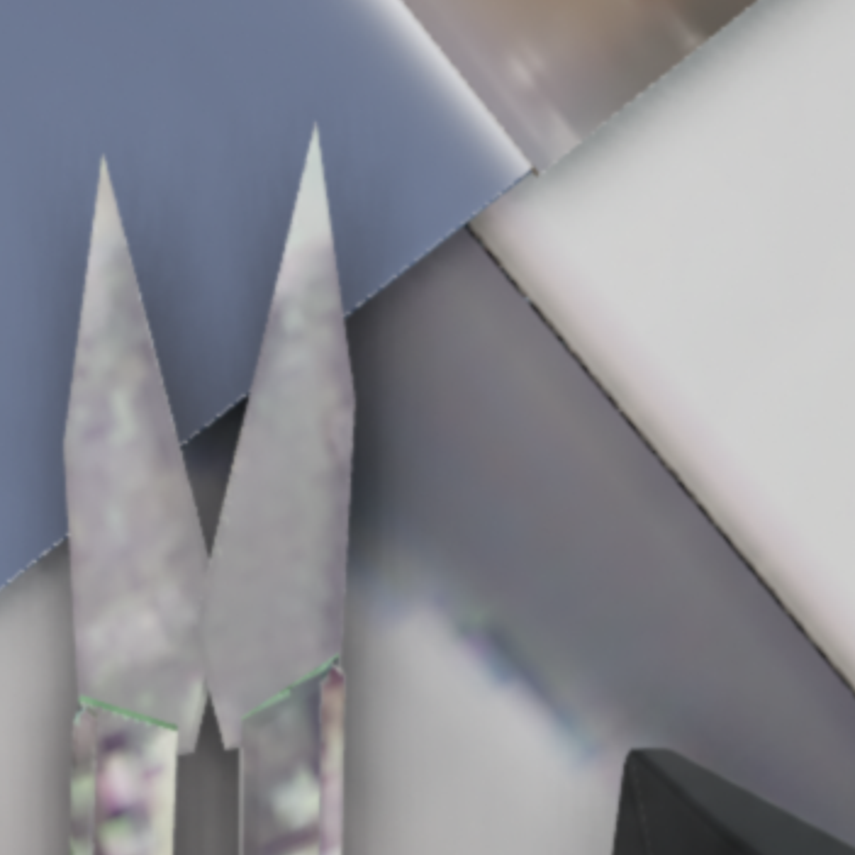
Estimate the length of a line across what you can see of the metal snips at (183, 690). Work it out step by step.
Physical size ~ 1.9 cm
Edges: (78, 690), (345, 691)
Size in the image = sqrt((345 - 78)**2 + (691 - 690)**2) = 267 px
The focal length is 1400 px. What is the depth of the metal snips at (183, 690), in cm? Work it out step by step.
Depth = focal length * physical size / size in the image = 1400 * 1.9 / 267 = 10.0 cm
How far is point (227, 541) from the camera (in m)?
0.097
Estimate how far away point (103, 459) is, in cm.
9.8
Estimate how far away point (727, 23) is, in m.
0.101
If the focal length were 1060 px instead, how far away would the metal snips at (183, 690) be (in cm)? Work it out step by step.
Depth = focal length * physical size / size in the image = 1060 * 1.9 / 267 = 7.5 cm
